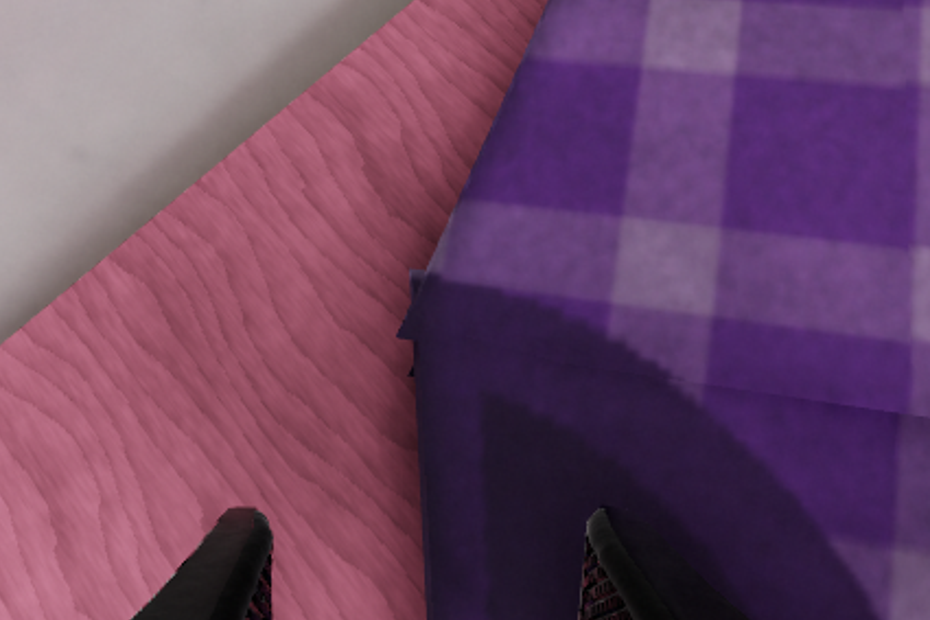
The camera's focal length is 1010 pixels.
the point at (458, 480) depth along approach from fingertips:
2.7 centimeters
the point at (344, 106) depth along approach from fingertips:
8.3 centimeters
the point at (344, 106) alignment move from the gripper axis:
Left by 1.2 centimeters / up by 4.1 centimeters
the point at (458, 480) side-to-side offset from the gripper axis:
Right by 0.6 centimeters
